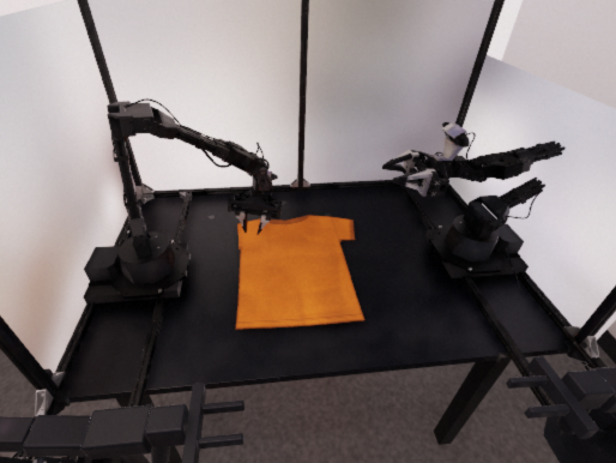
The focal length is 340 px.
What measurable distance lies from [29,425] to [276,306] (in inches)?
21.73

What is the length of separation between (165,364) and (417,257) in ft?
2.47

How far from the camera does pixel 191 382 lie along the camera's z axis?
0.74 meters

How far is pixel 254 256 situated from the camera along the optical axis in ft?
3.40

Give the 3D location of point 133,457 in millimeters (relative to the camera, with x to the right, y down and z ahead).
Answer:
(-306, 393, 607)

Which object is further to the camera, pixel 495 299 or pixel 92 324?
pixel 495 299

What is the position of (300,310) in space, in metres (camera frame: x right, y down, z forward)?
(-0.022, 0.201, 0.895)

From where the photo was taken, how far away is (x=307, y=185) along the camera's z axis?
1.32m

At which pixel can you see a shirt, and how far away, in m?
[295, 264], 1.019 m

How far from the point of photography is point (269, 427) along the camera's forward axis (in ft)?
4.53

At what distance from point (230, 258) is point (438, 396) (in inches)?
43.39

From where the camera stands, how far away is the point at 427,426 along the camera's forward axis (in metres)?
1.42

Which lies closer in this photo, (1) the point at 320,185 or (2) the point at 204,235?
(2) the point at 204,235

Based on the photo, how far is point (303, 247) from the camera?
1.08m

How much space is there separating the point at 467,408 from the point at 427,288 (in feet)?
1.65

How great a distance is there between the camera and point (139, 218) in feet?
2.64

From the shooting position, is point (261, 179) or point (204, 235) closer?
point (261, 179)

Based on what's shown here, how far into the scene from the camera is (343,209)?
1250 millimetres
